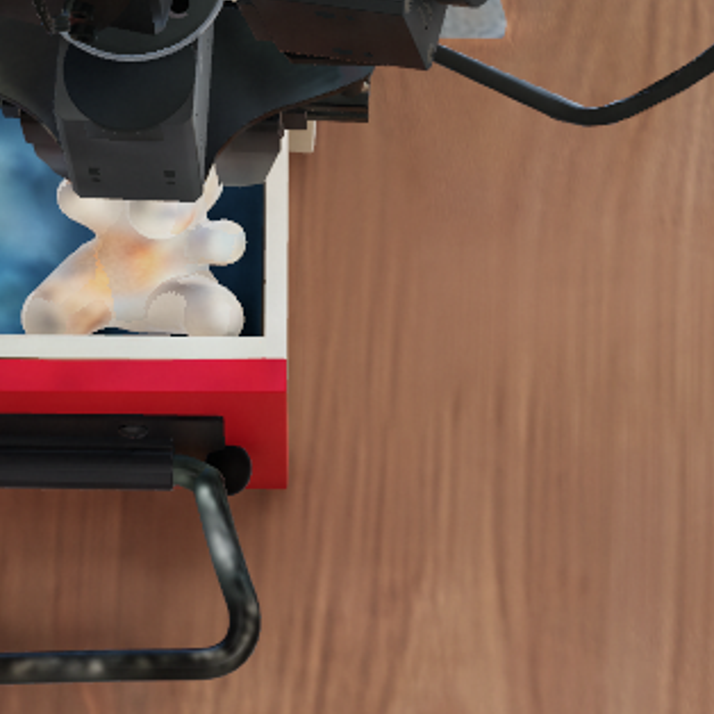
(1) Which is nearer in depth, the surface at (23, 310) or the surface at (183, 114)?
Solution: The surface at (183, 114) is nearer.
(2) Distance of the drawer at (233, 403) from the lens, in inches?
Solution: Depth: 32.8 inches.
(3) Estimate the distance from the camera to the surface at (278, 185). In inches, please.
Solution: About 33.1 inches from the camera.
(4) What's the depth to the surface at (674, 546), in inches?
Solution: 35.6 inches.
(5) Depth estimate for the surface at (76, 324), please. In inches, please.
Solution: I'd say 33.4 inches.
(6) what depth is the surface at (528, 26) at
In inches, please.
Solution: Roughly 37.4 inches from the viewpoint.
